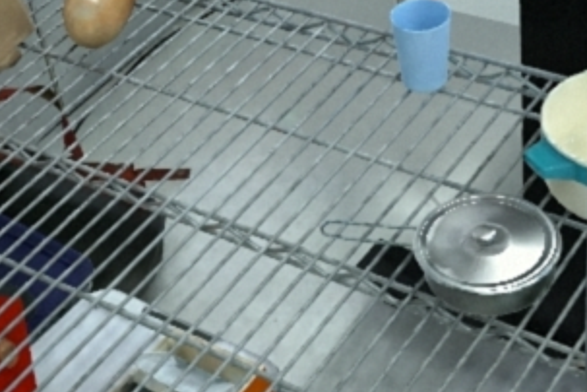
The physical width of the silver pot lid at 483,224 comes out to 9.8 centimetres.
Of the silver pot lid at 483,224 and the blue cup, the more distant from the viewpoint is the blue cup.
